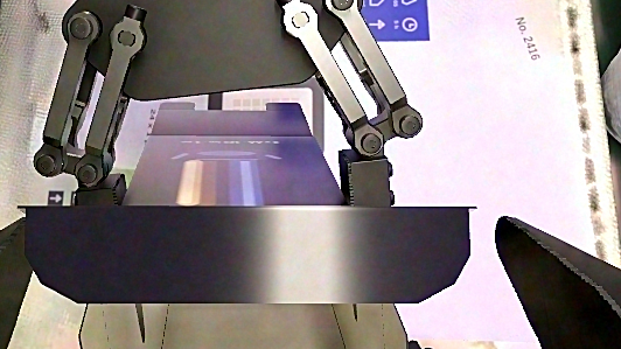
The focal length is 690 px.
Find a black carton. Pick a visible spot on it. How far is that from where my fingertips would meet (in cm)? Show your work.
Where the fingertips would meet: at (266, 213), depth: about 13.8 cm
Black carton: at (220, 273), depth: about 11.0 cm
Forward = object depth - fingertip depth = 11.0 - 13.8 = -2.8 cm
Right of the fingertips: about -0.9 cm
Down from the fingertips: about 0.7 cm
Distance = sqrt(forward^2 + right^2 + down^2) = sqrt((-2.8)^2 + (-0.9)^2 + 0.7^2) = 3.0 cm
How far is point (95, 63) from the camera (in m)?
0.215
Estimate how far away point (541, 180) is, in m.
0.435
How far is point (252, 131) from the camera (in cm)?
32.2
